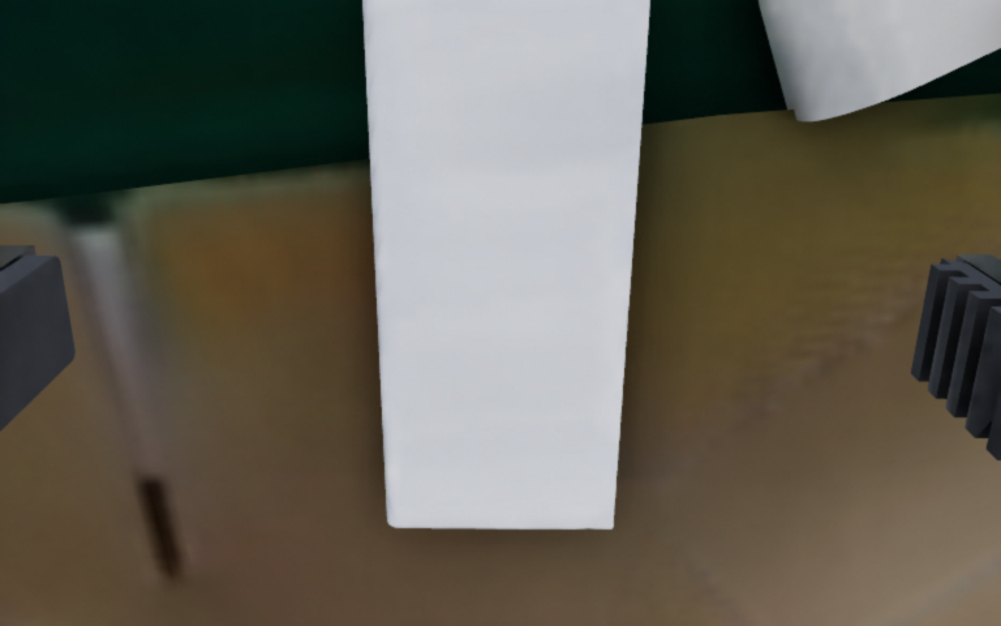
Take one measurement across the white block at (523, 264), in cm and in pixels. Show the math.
Actual span ~ 4.5 cm
Endpoints: (375, 264), (632, 264)
Span in the image = 632 - 375 = 257 px
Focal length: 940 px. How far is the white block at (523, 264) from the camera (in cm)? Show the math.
Depth = focal length * actual span / span in the image = 940 * 4.5 / 257 = 16.5 cm
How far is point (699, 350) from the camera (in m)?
0.190
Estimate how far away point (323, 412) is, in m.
0.194
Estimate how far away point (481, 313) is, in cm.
16.6
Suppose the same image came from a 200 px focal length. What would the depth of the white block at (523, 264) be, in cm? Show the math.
Depth = focal length * actual span / span in the image = 200 * 4.5 / 257 = 3.5 cm
